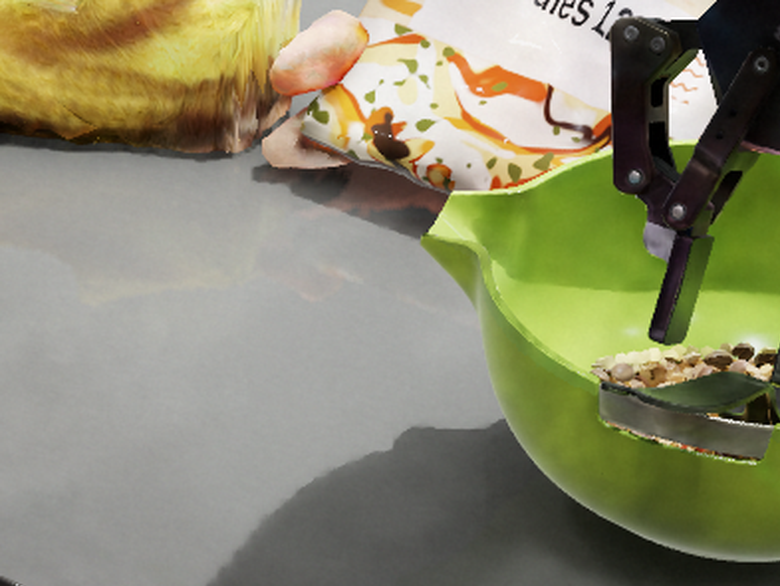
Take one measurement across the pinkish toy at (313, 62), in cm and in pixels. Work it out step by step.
Physical size ≈ 4.2 cm
Opposite edges: (278, 93), (361, 21)
Size in the image = √((361 - 278)² + (93 - 21)²) = 110 px
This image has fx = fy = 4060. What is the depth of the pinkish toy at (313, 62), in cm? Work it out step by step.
Depth = focal length · physical size / size in the image = 4060 · 4.2 / 110 = 155.0 cm
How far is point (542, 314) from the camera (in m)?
1.449
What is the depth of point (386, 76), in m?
1.571
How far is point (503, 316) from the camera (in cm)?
135.2
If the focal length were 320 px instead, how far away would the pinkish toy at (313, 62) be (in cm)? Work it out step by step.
Depth = focal length · physical size / size in the image = 320 · 4.2 / 110 = 12.2 cm
